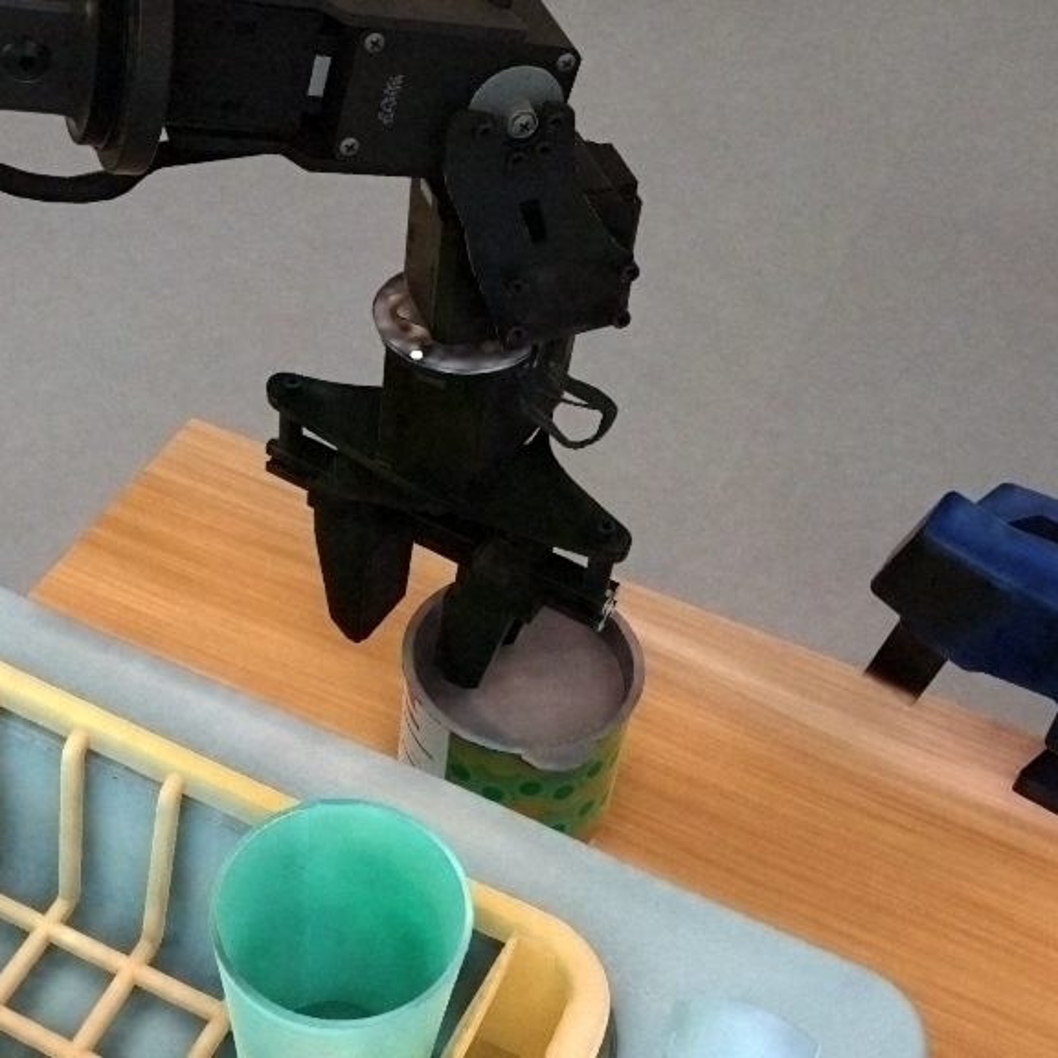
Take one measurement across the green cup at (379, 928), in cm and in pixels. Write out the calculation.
Actual span ≈ 4.9 cm
Opposite edges: (209, 928), (472, 928)
Apparent span = 472 - 209 = 263 px
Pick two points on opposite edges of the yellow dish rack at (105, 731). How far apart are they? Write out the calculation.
Actual span ≈ 8.4 cm
Opposite edges: (18, 670), (18, 1039)
Apparent span = 1039 - 670 = 369 px
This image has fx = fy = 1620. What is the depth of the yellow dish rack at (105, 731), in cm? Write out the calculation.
Depth = focal length × actual span / apparent span = 1620 × 8.4 / 369 = 36.9 cm
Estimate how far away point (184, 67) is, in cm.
30.0
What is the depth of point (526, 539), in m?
0.403
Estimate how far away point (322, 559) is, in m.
0.433
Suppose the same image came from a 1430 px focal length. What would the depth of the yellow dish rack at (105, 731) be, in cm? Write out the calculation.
Depth = focal length × actual span / apparent span = 1430 × 8.4 / 369 = 32.6 cm
